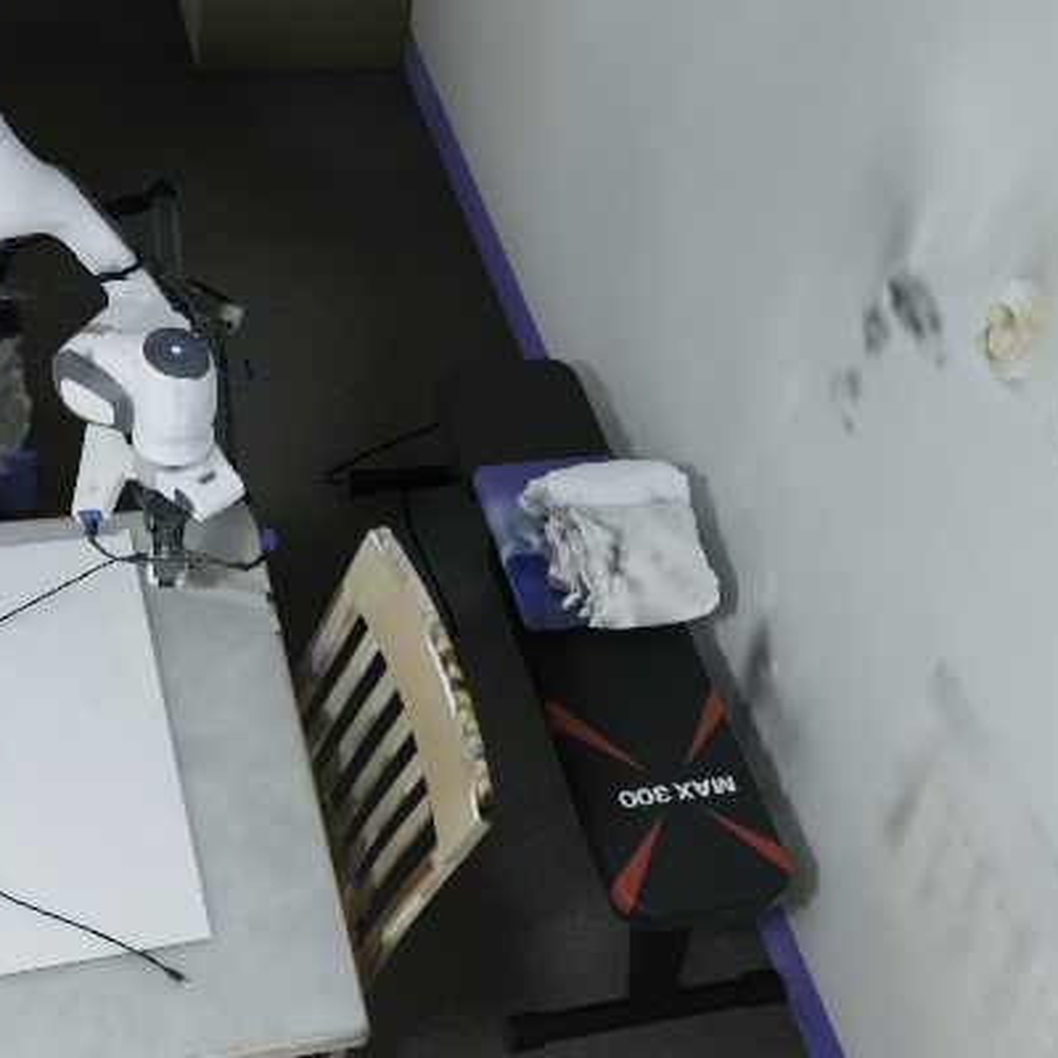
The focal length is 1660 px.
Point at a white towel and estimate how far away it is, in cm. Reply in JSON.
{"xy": [646, 519], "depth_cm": 258.0}
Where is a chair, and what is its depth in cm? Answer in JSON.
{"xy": [413, 667], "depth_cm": 196.3}
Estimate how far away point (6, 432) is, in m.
2.28
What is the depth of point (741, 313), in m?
2.63
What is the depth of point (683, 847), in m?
2.36
